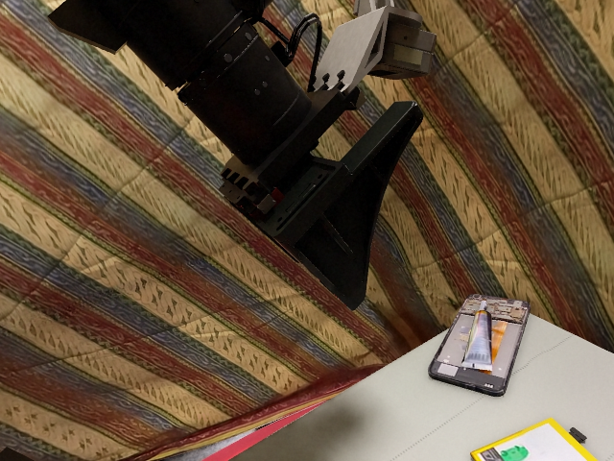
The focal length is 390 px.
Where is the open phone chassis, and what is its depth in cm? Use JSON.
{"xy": [441, 368], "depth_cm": 41.8}
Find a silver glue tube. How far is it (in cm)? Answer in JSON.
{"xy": [482, 354], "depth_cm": 41.5}
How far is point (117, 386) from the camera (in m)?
0.55
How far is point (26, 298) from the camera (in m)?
0.47
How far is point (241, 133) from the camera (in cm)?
21.6
